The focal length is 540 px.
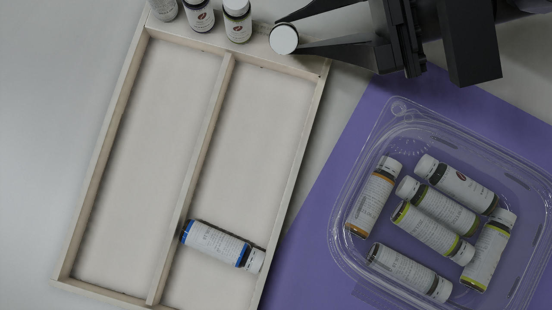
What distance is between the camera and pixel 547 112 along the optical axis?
1.751ft

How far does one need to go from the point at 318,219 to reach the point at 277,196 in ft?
0.14

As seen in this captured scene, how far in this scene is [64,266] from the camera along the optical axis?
1.565 ft

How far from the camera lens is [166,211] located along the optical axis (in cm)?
50.6

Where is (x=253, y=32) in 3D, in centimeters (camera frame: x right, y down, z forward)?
(-2.1, -11.5, 50.7)

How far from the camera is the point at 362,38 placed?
1.378 ft

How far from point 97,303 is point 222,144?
0.19 metres

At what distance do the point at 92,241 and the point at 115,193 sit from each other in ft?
0.16

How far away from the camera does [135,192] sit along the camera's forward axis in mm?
508

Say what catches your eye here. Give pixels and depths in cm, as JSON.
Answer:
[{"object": "white bottle", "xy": [198, 231], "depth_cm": 48.0}]

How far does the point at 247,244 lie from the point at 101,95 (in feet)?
0.66

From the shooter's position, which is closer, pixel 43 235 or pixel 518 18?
pixel 518 18

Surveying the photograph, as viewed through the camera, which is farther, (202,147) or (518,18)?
(202,147)

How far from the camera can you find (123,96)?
1.663ft

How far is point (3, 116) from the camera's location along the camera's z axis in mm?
517

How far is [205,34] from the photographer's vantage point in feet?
1.66

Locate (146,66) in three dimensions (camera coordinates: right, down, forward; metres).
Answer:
(-0.125, -0.086, 0.526)

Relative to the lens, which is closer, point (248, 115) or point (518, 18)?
point (518, 18)
